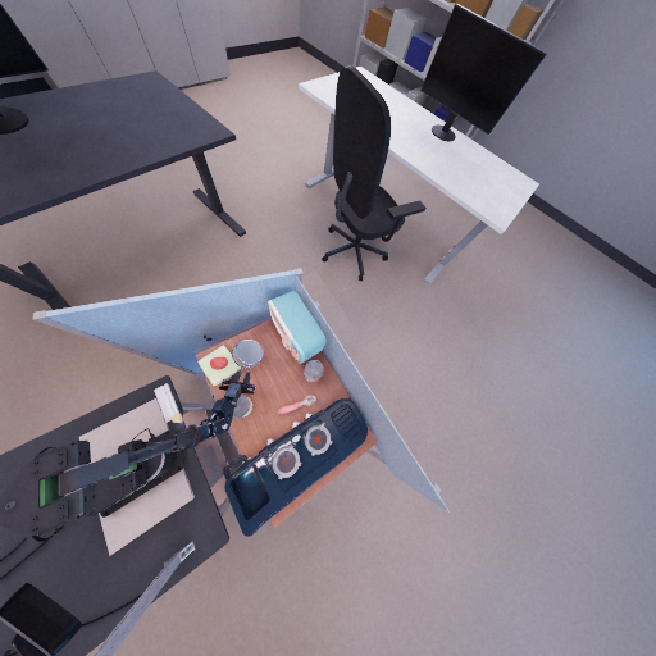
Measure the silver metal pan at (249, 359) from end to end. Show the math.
Actual size: about 9.5 cm
Endpoints: (237, 364), (258, 343)
Apparent size = sqrt((258 - 237)^2 + (364 - 343)^2) = 30 px
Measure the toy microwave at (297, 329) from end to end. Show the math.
Actual size: about 23.2 cm
Endpoints: (276, 297), (313, 354)
Apparent size = sqrt((313 - 276)^2 + (354 - 297)^2) = 68 px
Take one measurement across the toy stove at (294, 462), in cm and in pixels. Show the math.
Actual size: about 16.7 cm
Endpoints: (278, 438), (311, 486)
Apparent size = sqrt((311 - 278)^2 + (486 - 438)^2) = 58 px
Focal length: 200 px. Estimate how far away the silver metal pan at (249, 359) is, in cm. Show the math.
Depth = focal length * actual size / apparent size = 200 * 9.5 / 30 = 63.3 cm
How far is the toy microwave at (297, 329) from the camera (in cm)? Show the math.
Depth = focal length * actual size / apparent size = 200 * 23.2 / 68 = 68.2 cm
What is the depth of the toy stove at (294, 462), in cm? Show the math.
Depth = focal length * actual size / apparent size = 200 * 16.7 / 58 = 57.6 cm
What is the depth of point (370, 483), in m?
1.28
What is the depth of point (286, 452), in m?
0.62
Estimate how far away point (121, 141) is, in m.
1.02
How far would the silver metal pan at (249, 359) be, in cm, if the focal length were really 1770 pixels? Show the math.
Depth = focal length * actual size / apparent size = 1770 * 9.5 / 30 = 560.5 cm
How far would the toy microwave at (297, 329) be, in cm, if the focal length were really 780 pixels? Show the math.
Depth = focal length * actual size / apparent size = 780 * 23.2 / 68 = 266.1 cm
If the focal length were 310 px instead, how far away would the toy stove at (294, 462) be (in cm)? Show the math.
Depth = focal length * actual size / apparent size = 310 * 16.7 / 58 = 89.3 cm
